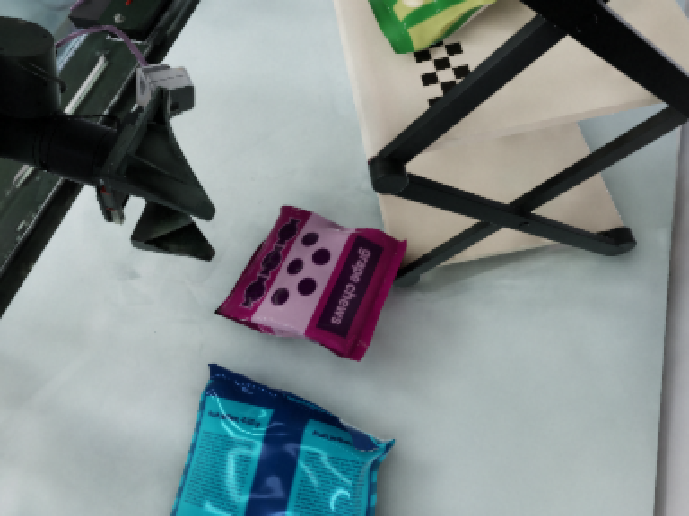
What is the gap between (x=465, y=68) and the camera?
36.7 cm

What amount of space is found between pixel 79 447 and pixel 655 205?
66.5 centimetres

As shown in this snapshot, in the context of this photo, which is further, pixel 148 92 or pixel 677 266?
pixel 677 266

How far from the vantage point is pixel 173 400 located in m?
0.532

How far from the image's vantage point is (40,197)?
0.673 metres

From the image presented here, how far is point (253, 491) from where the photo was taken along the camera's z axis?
0.440 m

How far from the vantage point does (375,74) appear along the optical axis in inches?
14.90

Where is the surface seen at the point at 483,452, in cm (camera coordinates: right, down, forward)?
(13.0, 18.1, 46.3)

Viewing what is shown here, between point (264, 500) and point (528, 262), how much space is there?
352mm

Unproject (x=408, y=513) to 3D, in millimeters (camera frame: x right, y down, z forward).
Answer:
(58, 230, 451)

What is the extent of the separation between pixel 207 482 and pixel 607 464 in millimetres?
361

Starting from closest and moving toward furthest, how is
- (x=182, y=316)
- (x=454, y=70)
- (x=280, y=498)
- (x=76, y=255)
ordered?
(x=454, y=70) → (x=280, y=498) → (x=182, y=316) → (x=76, y=255)

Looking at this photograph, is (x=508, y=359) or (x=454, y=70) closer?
(x=454, y=70)

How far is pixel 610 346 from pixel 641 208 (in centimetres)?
16.9

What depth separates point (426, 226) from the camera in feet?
1.788

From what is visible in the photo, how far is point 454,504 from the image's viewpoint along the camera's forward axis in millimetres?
448

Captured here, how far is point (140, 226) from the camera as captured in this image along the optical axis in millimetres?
507
